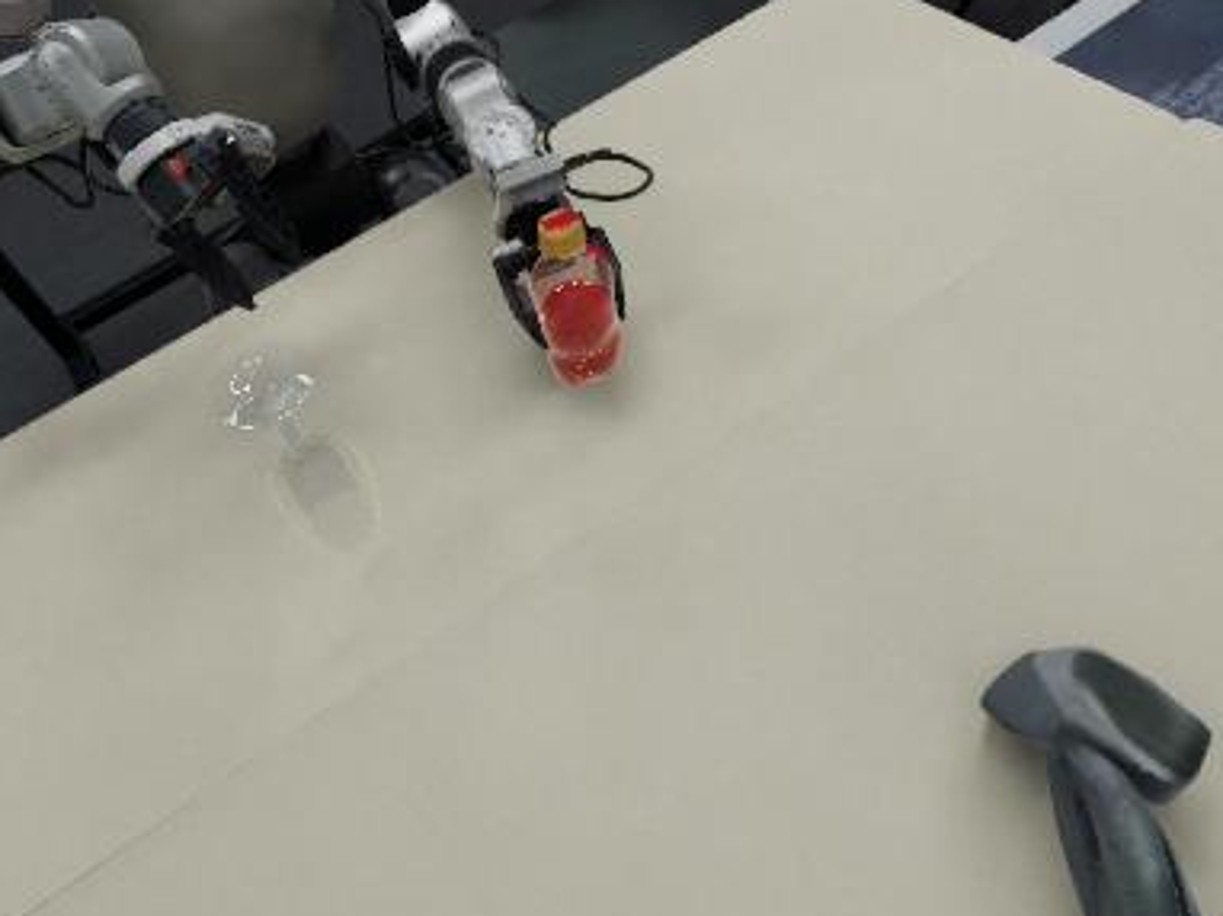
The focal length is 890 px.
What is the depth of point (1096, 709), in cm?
43.3
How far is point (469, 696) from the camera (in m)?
0.587
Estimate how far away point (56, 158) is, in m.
0.630
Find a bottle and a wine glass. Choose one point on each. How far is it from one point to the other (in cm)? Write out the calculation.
Bottle: pixel (565, 321), depth ≈ 62.7 cm
Wine glass: pixel (334, 494), depth ≈ 60.8 cm
Difference across the image ≈ 20.0 cm
Depth difference = 62.7 - 60.8 = 1.9 cm
Straight-line distance = sqrt(difference across the image^2 + depth difference^2) = sqrt(20.0^2 + 1.9^2) = 20.1 cm
